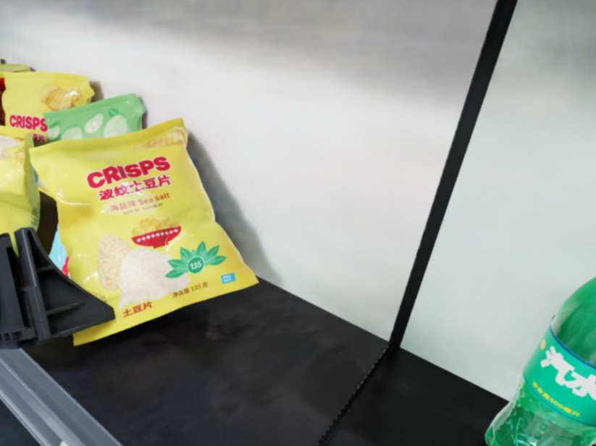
The distance separating the large yellow chip bag at pixel column 126, row 207 and the spot at pixel column 148, row 382 is roughly 17.8 cm.
The large yellow chip bag at pixel column 126, row 207 and the spot at pixel column 563, row 400 differ in depth, and the closer of them is the spot at pixel column 563, row 400.
distance from the spot at pixel column 292, row 238 to the spot at pixel column 341, row 227 is roughly 6.9 cm
From where the picture was taken, the spot at pixel column 292, row 238 is about 50.3 cm away.
